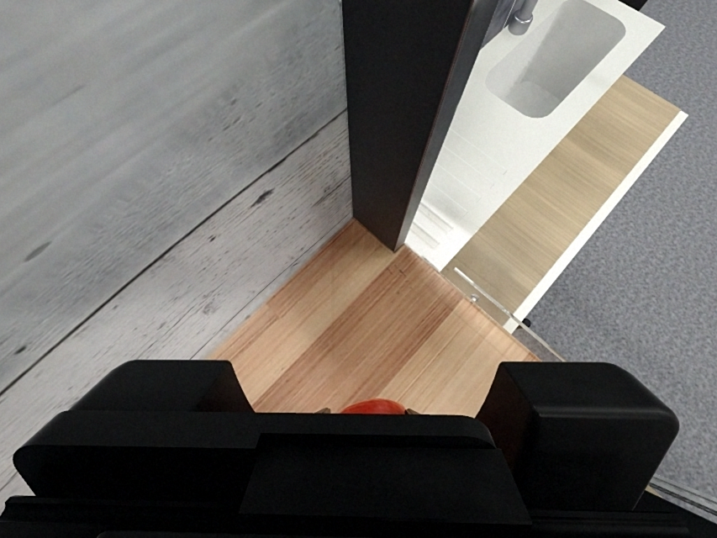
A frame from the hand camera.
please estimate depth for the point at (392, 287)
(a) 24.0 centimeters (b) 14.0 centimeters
a
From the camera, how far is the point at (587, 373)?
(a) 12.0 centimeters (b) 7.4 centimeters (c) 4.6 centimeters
c
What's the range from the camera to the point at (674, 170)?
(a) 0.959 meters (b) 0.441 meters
a
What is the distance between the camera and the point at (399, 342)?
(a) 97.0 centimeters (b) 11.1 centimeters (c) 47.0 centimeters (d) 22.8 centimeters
d
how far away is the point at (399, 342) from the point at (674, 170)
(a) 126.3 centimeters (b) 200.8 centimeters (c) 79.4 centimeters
a
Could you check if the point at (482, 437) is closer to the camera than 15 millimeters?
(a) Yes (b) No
b
